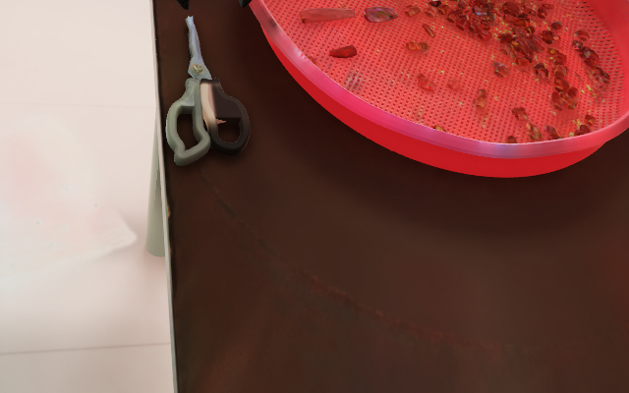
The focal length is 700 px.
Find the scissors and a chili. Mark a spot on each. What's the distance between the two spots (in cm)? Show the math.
Scissors: at (203, 103), depth ≈ 70.3 cm
Chili: at (374, 14), depth ≈ 83.7 cm
Gap across the image ≈ 22.1 cm
Depth gap = 83.7 - 70.3 = 13.4 cm
Straight-line distance = sqrt(gap across the image^2 + depth gap^2) = sqrt(22.1^2 + 13.4^2) = 25.8 cm
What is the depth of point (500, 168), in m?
0.724
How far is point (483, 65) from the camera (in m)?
0.849
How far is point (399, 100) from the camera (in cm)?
78.3
